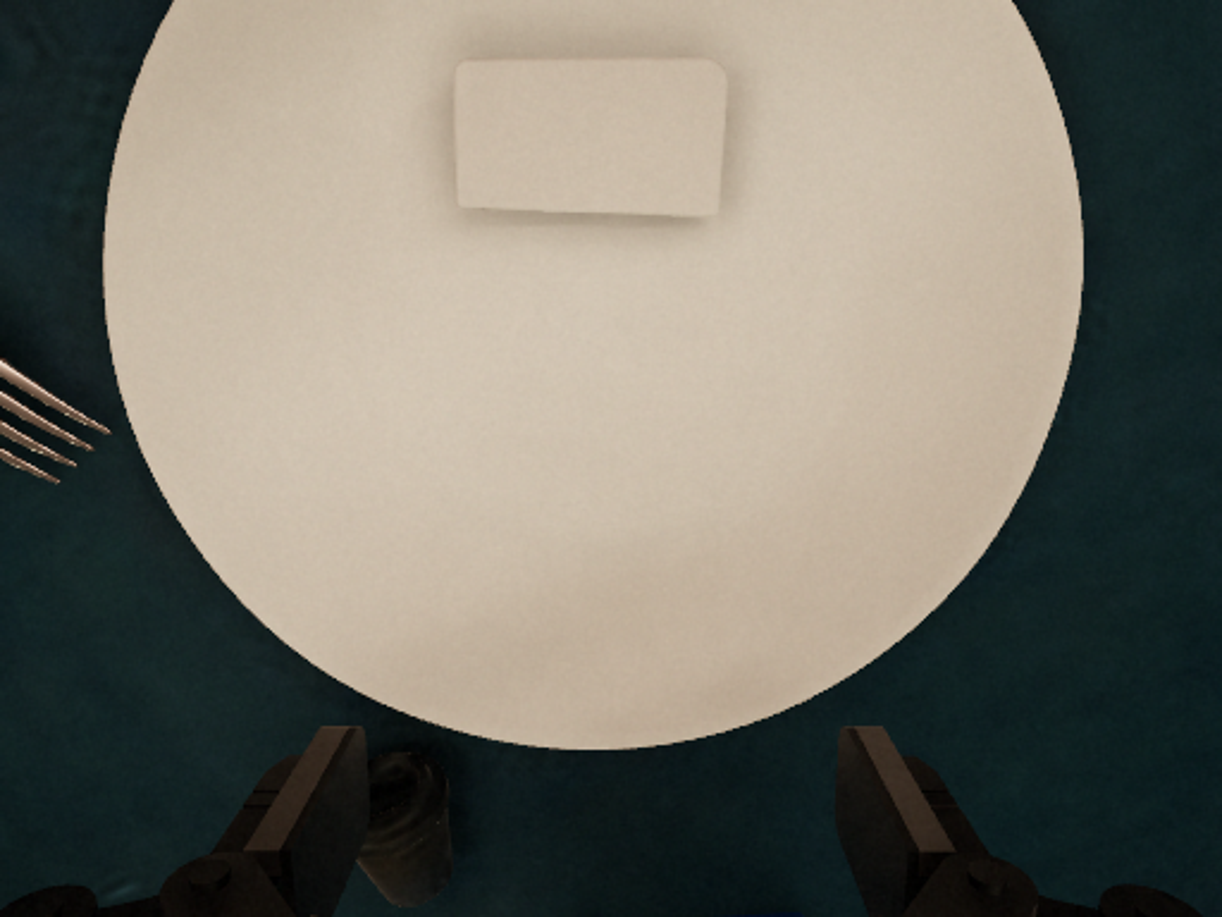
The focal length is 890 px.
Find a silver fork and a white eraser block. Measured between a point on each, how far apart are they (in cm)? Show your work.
Silver fork: pixel (53, 399), depth ≈ 20.6 cm
White eraser block: pixel (609, 130), depth ≈ 18.4 cm
Offset in the image plane ≈ 13.9 cm
Depth offset = 20.6 - 18.4 = 2.2 cm
Distance = √(offset in the image plane² + depth offset²) = √(13.9² + 2.2²) = 14.1 cm
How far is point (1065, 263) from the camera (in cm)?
18.8
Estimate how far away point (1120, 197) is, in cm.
20.2
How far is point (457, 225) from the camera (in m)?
0.202
